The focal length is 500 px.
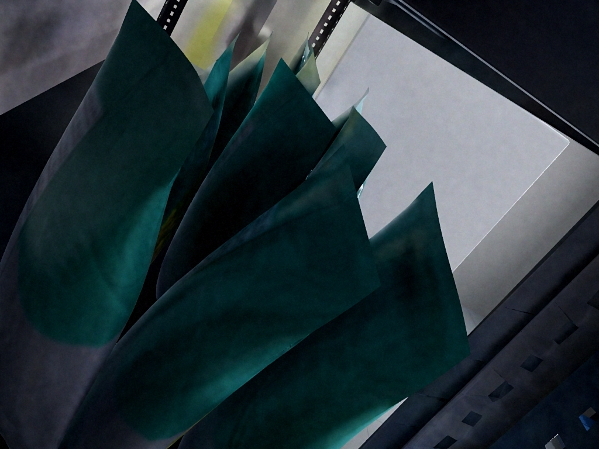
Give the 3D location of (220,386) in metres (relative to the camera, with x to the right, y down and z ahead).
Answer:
(-0.035, 0.072, 0.223)

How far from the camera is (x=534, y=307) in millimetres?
198

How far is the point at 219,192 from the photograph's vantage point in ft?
1.310

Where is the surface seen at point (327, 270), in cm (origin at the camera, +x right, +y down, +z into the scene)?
(1.3, 2.0, 22.2)

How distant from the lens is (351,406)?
194 mm

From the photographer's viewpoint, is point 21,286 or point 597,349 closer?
point 597,349

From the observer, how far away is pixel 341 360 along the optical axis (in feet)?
0.700

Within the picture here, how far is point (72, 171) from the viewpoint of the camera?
260 millimetres

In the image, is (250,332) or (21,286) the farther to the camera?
(21,286)

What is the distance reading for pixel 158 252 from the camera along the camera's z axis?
405 millimetres

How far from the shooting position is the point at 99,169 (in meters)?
0.239

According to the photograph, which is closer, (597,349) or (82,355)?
(597,349)

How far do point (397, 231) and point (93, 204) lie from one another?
0.161m

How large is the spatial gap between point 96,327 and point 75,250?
4.0cm

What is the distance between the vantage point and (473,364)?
0.211 meters

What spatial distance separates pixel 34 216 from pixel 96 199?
0.069 metres

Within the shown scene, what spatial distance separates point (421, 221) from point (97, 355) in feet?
0.606
